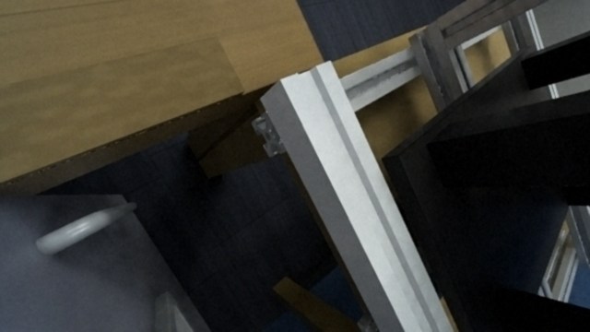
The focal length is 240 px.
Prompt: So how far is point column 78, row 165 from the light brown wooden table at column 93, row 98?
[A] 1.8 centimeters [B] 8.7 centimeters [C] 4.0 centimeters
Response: [C] 4.0 centimeters

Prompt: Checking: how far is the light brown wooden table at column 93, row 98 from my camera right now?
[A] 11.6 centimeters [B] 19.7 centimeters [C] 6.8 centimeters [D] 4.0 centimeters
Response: [A] 11.6 centimeters

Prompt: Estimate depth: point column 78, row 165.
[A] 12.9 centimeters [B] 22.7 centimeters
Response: [A] 12.9 centimeters

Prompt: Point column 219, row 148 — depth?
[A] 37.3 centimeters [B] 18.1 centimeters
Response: [A] 37.3 centimeters

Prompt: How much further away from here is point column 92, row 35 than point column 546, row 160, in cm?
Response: 2.3 centimeters

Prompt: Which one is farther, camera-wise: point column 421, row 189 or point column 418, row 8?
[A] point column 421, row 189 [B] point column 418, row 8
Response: [B] point column 418, row 8

